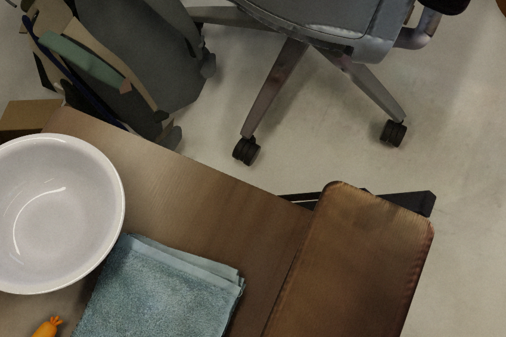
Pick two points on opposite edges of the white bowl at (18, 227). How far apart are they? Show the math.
Physical span ~ 20.8 cm
Edge pixels: (42, 133), (42, 293)
Span in pixels = 293 - 133 = 160 px
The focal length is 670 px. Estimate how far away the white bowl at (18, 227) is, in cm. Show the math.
Depth = focal length * physical span / span in pixels = 670 * 20.8 / 160 = 87.1 cm
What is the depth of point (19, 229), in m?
0.882
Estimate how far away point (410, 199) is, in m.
0.819
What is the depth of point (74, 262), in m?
0.860
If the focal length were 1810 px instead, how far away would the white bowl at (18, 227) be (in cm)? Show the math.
Depth = focal length * physical span / span in pixels = 1810 * 20.8 / 160 = 235.3 cm
